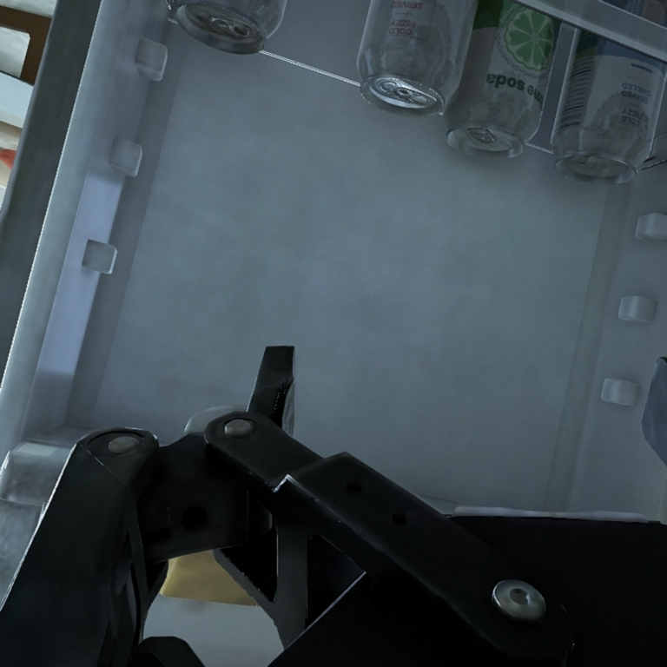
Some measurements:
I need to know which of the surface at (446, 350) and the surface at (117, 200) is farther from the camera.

I'd go with the surface at (446, 350).

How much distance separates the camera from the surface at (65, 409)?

Looks like 41.8 centimeters.

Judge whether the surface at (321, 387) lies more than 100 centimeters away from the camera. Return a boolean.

False

